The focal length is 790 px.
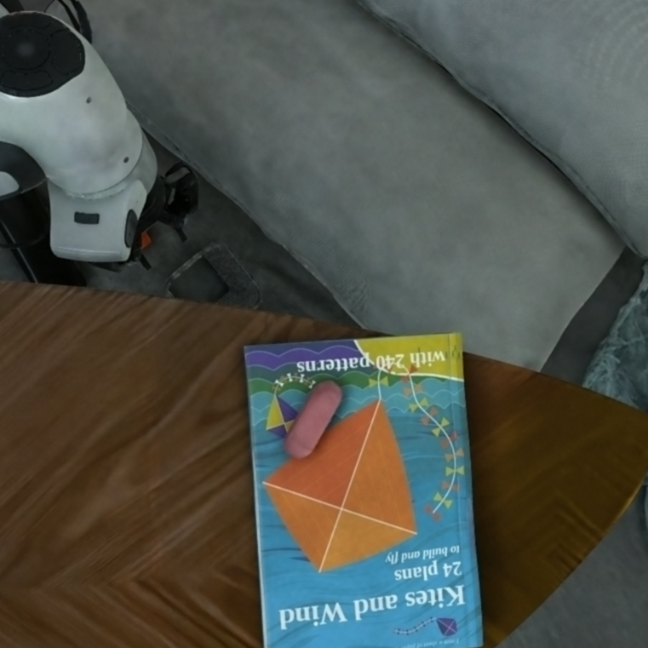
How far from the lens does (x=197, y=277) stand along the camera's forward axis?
1.090m

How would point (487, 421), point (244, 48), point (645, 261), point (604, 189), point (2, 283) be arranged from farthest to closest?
point (645, 261)
point (604, 189)
point (244, 48)
point (487, 421)
point (2, 283)

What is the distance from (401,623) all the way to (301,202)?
51.0cm

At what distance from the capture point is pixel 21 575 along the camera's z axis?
54.9cm

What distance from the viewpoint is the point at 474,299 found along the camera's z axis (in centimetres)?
94.6

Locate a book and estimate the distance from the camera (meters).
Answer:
[335, 524], 0.560 meters

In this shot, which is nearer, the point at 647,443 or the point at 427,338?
the point at 427,338

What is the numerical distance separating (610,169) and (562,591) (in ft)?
1.944

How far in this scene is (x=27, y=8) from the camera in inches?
43.78

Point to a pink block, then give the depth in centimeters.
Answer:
(329, 401), 55.1 centimeters

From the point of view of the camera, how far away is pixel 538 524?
62.6cm

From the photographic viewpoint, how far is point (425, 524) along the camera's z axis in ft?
1.889

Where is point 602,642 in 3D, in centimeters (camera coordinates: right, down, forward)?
(40.5, 46.3, 113.7)

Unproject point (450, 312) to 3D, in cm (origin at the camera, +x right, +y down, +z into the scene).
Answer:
(15.0, -1.4, 93.9)

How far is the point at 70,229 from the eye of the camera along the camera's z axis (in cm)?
67.4

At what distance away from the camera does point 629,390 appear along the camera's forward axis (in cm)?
109.3

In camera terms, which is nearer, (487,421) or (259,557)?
(259,557)

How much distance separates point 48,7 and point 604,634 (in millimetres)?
1111

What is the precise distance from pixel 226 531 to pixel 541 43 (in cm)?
65.6
